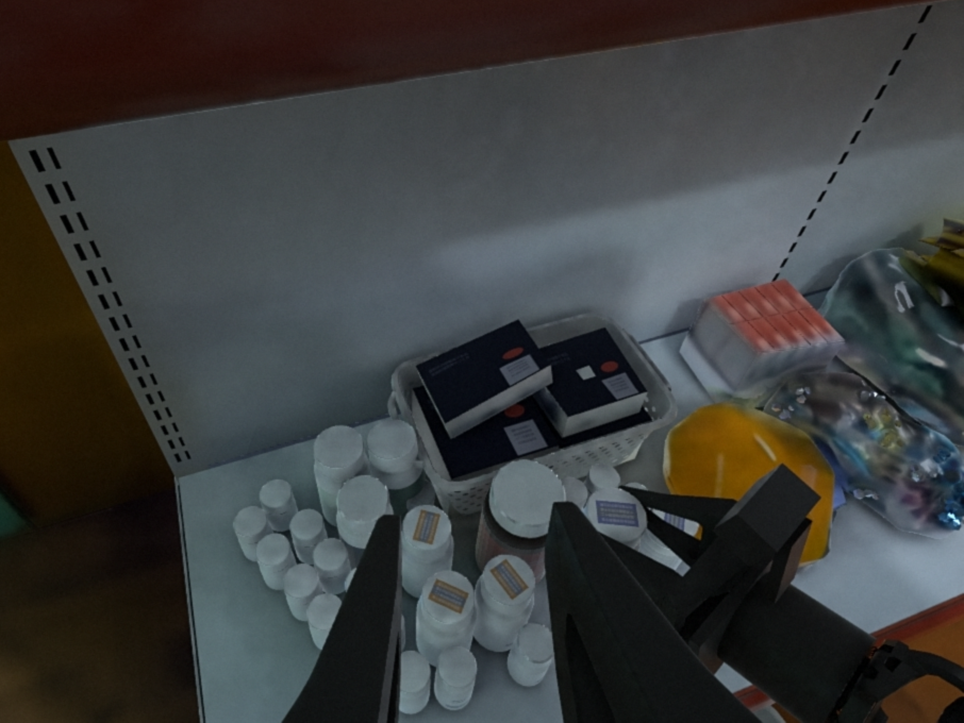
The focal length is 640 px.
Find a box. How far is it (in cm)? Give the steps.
Location: (484, 362)
Endpoints: (432, 402), (538, 347)
Size in the image = sqrt((538 - 432)^2 + (402 - 347)^2) = 119 px
Physical size: about 10.8 cm
Depth = focal length * physical size / size in the image = 640 * 10.8 / 119 = 58.1 cm
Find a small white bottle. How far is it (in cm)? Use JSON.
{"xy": [460, 660], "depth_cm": 46.8}
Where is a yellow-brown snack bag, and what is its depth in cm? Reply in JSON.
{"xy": [938, 285], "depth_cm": 71.3}
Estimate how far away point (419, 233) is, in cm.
52.3
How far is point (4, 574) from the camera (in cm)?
74.2
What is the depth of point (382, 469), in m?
0.544
